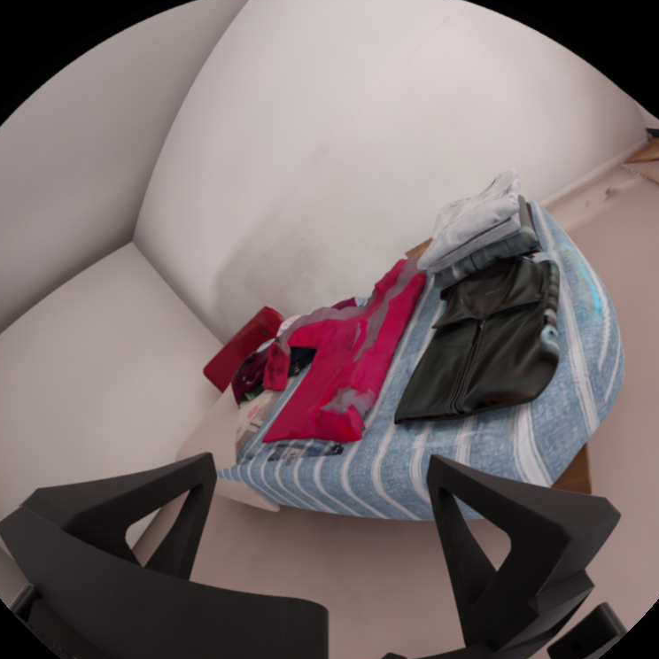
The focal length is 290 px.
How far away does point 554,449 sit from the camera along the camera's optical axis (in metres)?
0.292

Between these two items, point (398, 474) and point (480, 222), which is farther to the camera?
point (480, 222)

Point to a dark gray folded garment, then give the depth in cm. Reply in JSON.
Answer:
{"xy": [462, 267], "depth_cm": 58.0}

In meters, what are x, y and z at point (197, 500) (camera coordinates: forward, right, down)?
(0.091, -0.050, 0.065)

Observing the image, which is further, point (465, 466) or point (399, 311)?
point (399, 311)

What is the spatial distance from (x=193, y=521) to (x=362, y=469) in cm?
41.0

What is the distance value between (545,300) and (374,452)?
1.188 feet

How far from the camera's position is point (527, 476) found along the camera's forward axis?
0.281 meters

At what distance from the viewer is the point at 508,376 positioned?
294mm

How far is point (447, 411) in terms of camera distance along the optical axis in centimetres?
36.6

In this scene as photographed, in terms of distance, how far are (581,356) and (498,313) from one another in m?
0.168

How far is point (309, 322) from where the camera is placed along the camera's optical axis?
109.6cm

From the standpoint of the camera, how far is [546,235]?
1.718 feet

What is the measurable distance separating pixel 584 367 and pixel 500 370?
0.129 metres

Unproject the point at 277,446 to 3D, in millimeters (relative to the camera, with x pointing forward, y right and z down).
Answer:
(718, -135, 306)

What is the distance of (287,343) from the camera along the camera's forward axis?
3.511ft

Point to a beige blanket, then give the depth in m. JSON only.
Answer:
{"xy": [215, 435], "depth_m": 1.150}

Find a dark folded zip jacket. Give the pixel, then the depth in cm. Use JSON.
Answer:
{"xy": [504, 324], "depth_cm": 40.4}

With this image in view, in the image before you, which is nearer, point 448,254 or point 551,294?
point 551,294

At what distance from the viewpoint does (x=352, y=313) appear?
3.589 ft
